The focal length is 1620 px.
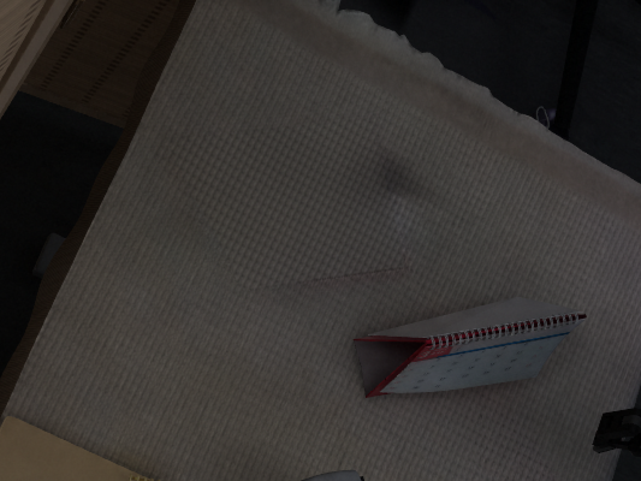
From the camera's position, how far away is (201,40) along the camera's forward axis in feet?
6.38

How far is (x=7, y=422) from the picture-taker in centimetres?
174.0

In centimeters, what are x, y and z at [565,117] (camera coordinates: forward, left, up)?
(287.6, -43.6, 21.9)

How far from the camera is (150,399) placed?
1.82 meters

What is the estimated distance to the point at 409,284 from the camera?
1.98 m

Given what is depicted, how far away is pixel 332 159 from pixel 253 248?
158mm

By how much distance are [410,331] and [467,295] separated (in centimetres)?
17.5

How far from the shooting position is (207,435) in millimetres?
1833

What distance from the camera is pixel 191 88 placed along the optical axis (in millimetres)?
1926

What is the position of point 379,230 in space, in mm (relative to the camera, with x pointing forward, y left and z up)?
(1976, -72, 12)

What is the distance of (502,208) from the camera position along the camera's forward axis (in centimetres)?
204.7

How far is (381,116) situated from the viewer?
6.606 feet

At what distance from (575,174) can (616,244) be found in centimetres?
10.5

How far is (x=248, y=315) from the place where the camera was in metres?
1.89

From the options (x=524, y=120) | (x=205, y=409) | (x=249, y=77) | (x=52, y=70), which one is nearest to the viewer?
(x=205, y=409)

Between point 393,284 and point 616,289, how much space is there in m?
0.31

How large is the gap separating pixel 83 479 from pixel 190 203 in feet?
1.14

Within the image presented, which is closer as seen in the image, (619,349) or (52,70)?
(619,349)

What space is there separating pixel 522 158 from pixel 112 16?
1.986 feet

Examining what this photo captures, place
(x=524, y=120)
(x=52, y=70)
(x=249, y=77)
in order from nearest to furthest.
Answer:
(x=249, y=77) < (x=524, y=120) < (x=52, y=70)

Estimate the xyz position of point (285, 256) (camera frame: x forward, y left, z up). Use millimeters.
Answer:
(1920, 41, -19)
